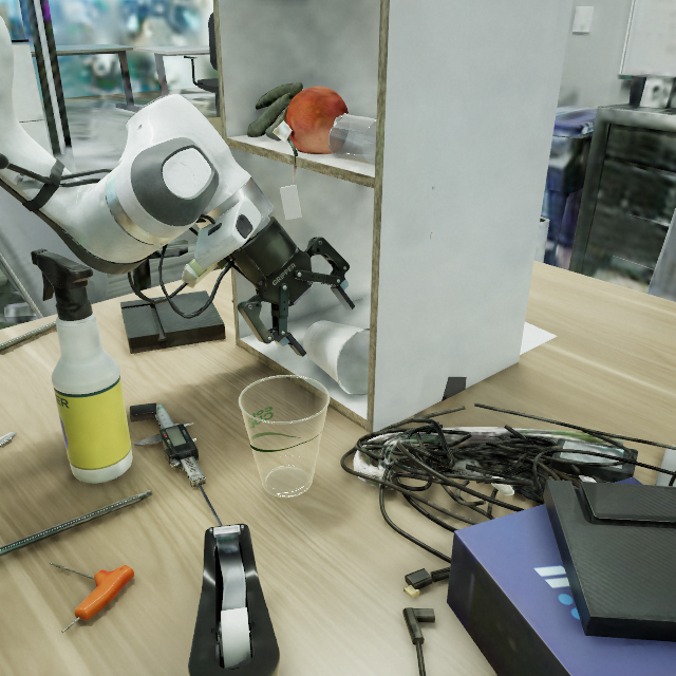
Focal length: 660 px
Pixel (444, 585) and the digital caliper @ (181, 457): distance?
1) 135.1 cm
2) 32.8 cm
3) 66.5 cm
2)
Which is closest to the camera between the spray bottle @ (87, 379) and pixel (238, 632)?
1) the spray bottle @ (87, 379)
2) pixel (238, 632)
2)
Less than 50 cm from the camera: is that where the digital caliper @ (181, 457) is?
1) No
2) Yes
1)
How far is the clear plastic cup @ (296, 417) from where the picture was taken?
1) 198.3 cm
2) 121.3 cm
3) 74.2 cm
4) 45.4 cm
3)
